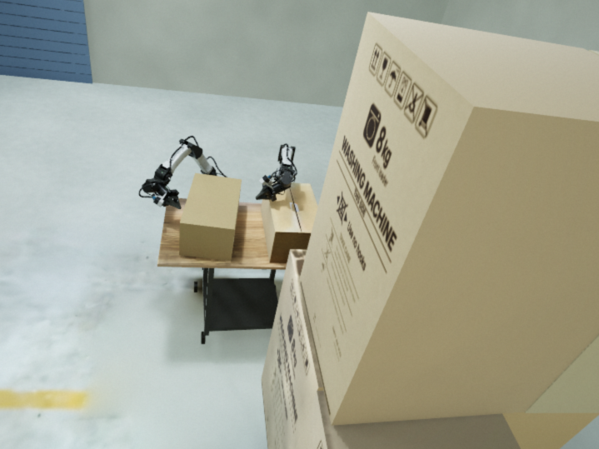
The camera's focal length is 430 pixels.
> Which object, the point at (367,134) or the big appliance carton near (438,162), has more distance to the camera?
The point at (367,134).
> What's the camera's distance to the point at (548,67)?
~1.001 m.
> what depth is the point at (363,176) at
~1.116 m.
